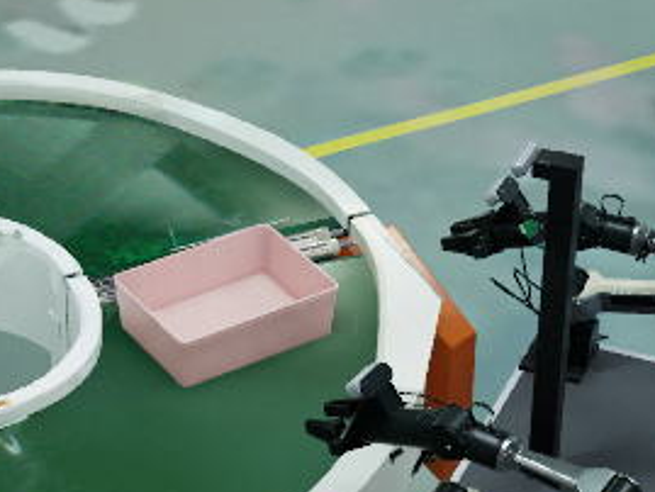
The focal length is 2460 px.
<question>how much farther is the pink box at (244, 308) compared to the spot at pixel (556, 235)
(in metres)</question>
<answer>0.56</answer>
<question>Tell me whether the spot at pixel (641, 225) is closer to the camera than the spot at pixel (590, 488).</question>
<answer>nope</answer>
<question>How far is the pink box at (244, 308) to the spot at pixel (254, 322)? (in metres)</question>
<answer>0.18</answer>
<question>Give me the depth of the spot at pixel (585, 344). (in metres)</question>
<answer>4.08</answer>
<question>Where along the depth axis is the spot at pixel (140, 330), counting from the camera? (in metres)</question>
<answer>4.08</answer>
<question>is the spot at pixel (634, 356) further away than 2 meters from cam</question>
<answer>yep</answer>
